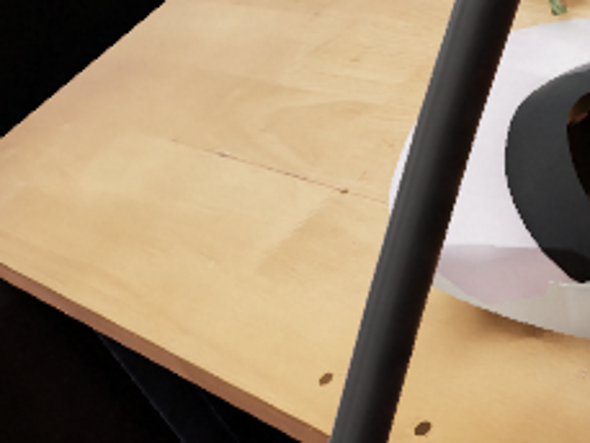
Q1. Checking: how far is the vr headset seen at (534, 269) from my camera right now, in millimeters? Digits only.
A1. 641

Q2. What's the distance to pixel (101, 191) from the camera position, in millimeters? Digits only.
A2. 1028

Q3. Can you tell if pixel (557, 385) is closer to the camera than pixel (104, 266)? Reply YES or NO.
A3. YES

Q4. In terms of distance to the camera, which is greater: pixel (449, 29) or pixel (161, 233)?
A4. pixel (161, 233)

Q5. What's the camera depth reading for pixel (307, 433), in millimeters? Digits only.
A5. 724

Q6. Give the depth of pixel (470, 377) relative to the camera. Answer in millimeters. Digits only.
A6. 674

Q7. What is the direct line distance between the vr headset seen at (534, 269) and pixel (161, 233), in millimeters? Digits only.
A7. 355

